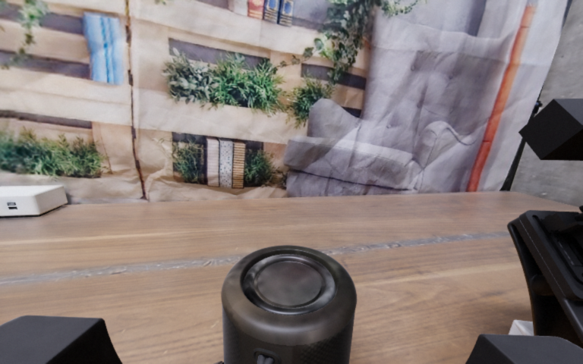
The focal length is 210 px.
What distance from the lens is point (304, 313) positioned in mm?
103

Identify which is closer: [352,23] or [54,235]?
[54,235]

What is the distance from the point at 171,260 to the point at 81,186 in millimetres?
376

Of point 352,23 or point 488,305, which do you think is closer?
point 488,305

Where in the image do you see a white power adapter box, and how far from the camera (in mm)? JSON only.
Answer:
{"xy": [28, 202], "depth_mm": 413}

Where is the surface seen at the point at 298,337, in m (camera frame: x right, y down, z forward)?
(0.003, 0.068, 0.091)

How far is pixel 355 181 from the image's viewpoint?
0.621 metres

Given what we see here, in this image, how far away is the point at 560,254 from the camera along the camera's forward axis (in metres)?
0.118

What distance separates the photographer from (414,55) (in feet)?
1.832

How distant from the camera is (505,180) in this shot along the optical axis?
2.431 feet

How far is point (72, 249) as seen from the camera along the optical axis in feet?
1.055

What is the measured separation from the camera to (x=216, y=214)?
1.512 ft

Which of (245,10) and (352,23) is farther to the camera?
(352,23)

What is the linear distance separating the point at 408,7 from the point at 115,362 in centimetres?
77.5

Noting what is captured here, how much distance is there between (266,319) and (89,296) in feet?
0.871

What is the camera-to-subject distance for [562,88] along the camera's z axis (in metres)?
0.627

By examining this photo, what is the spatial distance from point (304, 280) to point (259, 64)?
0.494 meters

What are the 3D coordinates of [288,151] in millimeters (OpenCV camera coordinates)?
(-9, -79, 534)
